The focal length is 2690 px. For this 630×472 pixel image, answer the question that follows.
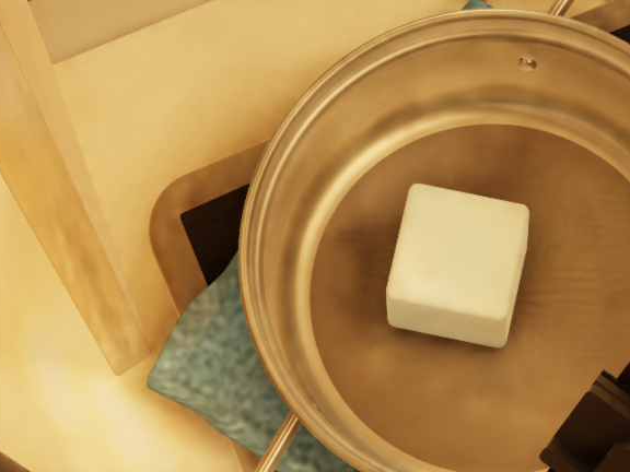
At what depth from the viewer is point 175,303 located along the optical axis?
56.2cm

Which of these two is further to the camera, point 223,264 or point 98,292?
point 223,264

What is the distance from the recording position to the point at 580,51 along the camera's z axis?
21.14 inches

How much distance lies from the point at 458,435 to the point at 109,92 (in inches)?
4.32

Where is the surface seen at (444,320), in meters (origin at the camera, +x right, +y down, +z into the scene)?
(0.026, 0.017, 0.531)

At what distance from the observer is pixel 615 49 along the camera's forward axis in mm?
533

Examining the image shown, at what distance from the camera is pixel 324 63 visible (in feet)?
1.902

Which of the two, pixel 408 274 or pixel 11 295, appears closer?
pixel 408 274

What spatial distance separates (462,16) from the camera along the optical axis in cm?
53.5

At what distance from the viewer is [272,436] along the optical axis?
0.540 m

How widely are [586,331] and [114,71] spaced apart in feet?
0.389

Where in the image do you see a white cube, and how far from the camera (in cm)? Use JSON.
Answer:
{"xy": [442, 276], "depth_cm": 52.4}

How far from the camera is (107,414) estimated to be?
557mm

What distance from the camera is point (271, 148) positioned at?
0.528m

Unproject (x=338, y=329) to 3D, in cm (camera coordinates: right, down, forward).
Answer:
(0.5, 1.9, 54.7)

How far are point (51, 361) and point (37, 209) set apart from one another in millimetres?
110

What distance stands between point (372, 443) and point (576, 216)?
6.4 centimetres

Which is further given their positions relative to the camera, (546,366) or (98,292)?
(546,366)
